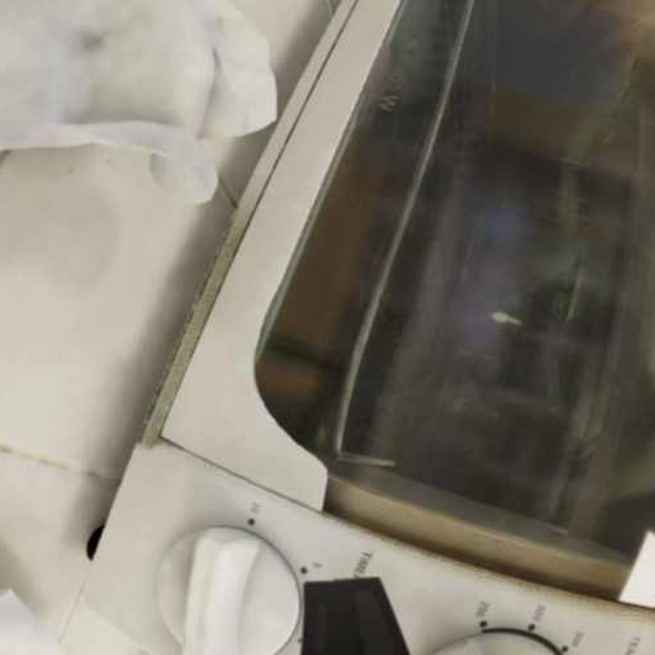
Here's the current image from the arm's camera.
**Question:** 5.9 cm — is pixel <5, 486> closer than that to the camera? Format: JSON
**Answer:** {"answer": false}

**Question:** Quick one: depth of pixel <459, 629>, in centimeters? Format: JSON
**Answer:** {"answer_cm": 10.7}

**Question:** depth check: pixel <363, 568> vs pixel <199, 211>, which is farther
Format: JSON
**Answer:** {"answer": "pixel <199, 211>"}

**Question:** What's the spatial distance between pixel <0, 471> and pixel <5, 486>, in centimeters? Format: JSON
**Answer:** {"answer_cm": 0.6}

